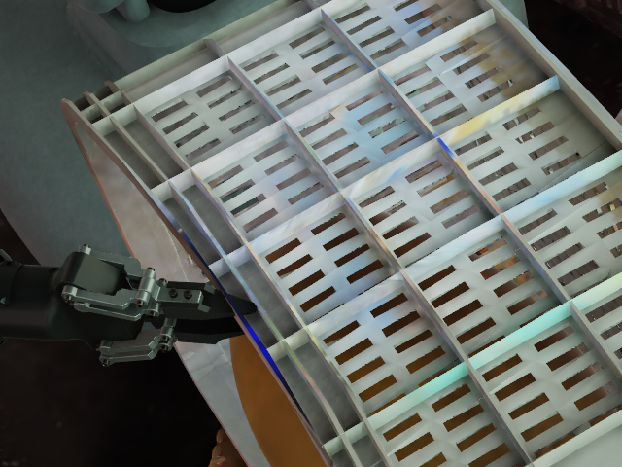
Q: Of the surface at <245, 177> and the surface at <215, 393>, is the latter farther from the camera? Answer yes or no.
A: Yes.
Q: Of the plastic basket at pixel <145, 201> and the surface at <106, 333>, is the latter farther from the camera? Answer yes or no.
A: No.
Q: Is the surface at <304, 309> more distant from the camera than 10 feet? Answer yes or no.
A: No.
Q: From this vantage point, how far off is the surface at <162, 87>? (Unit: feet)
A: About 4.8 feet.
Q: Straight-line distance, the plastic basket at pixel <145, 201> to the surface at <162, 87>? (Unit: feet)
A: About 0.4 feet.
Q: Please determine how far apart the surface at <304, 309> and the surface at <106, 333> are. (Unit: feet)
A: About 0.5 feet.
